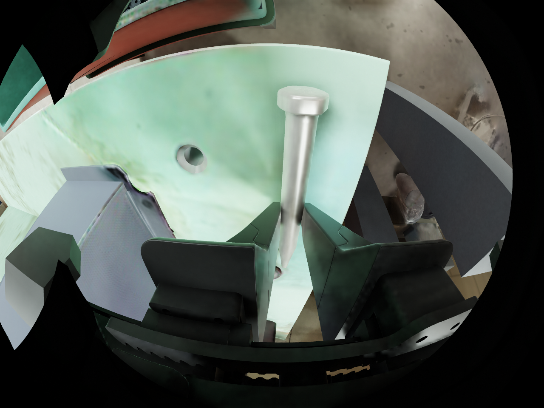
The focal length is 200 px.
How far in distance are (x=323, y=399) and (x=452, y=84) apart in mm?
1149

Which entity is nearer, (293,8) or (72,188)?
(72,188)

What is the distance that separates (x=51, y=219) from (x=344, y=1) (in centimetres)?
94.3

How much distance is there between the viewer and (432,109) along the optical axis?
344 millimetres

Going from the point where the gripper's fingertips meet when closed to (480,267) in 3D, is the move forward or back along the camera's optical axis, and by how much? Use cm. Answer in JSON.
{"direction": "forward", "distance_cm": 6.2}

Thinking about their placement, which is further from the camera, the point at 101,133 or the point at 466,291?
the point at 466,291

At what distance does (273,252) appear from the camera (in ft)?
0.254

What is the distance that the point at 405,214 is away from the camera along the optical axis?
896mm

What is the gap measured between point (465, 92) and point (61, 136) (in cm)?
129.4

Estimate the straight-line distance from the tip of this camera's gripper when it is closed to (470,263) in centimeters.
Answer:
29.2

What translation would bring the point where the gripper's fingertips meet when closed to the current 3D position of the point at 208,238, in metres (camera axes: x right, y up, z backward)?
(-0.060, -0.024, -0.041)

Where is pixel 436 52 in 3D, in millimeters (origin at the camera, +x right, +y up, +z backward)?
(701, 645, -491)

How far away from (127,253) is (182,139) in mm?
101

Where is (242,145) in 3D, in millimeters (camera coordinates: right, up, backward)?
(-15, 29, -98)

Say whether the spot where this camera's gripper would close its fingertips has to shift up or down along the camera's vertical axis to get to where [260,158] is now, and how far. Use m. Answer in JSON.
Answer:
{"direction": "up", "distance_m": 0.027}

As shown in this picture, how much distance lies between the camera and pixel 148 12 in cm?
9.7

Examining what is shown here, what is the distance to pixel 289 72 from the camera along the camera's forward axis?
0.234 ft

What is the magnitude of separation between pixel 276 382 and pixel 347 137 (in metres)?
0.100

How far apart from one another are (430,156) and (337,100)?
354mm

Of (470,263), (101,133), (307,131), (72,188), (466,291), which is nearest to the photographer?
(307,131)

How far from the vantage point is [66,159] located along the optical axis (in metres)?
0.108

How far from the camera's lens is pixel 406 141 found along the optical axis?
382mm

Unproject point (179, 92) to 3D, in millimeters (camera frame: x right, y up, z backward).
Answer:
(-43, 52, -79)

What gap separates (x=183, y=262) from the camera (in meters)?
0.042

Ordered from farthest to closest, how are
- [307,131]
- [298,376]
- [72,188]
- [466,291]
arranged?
[466,291] > [72,188] > [307,131] > [298,376]

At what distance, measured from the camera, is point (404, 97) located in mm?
383

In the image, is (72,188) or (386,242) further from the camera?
(386,242)
